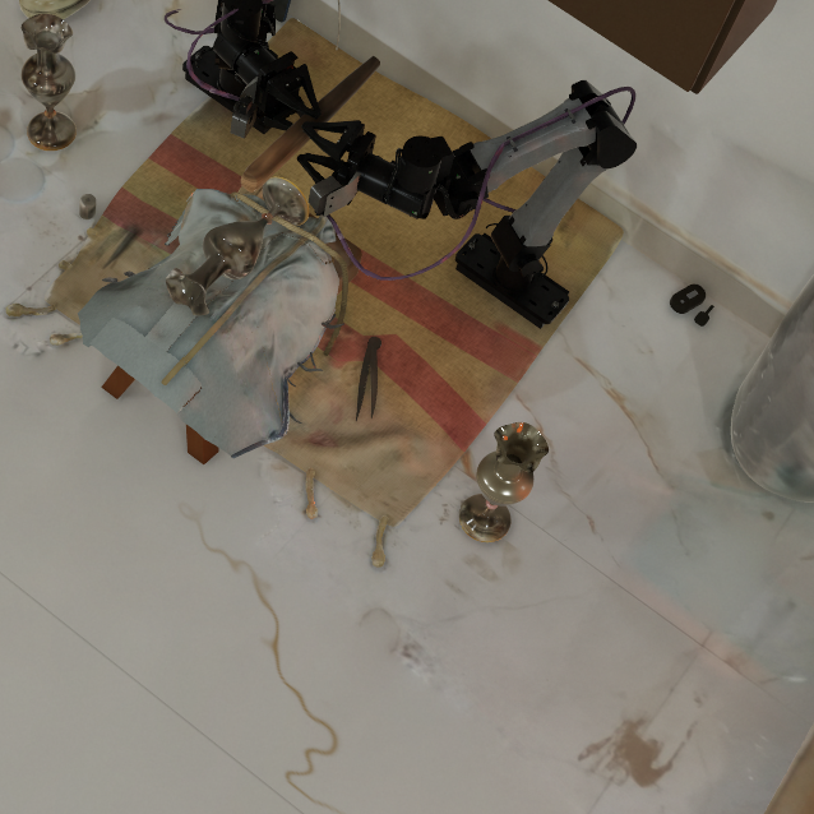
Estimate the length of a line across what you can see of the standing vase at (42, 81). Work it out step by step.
Physical size ~ 8.1 cm
Edges: (23, 82), (73, 81)
Size in the image = sqrt((73 - 23)**2 + (82 - 81)**2) = 50 px
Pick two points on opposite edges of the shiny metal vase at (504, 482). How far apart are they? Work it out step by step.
Physical size ~ 8.5 cm
Edges: (477, 470), (529, 494)
Size in the image = sqrt((529 - 477)**2 + (494 - 470)**2) = 57 px
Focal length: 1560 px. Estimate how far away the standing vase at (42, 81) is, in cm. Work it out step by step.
Depth = focal length * physical size / size in the image = 1560 * 8.1 / 50 = 252.7 cm
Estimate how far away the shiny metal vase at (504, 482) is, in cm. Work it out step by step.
Depth = focal length * physical size / size in the image = 1560 * 8.5 / 57 = 232.6 cm
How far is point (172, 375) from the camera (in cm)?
221.3
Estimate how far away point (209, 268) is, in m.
2.245
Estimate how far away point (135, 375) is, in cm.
221.8
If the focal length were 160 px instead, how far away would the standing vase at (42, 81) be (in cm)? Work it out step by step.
Depth = focal length * physical size / size in the image = 160 * 8.1 / 50 = 25.9 cm
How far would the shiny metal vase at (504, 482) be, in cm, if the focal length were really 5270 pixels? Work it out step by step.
Depth = focal length * physical size / size in the image = 5270 * 8.5 / 57 = 785.9 cm
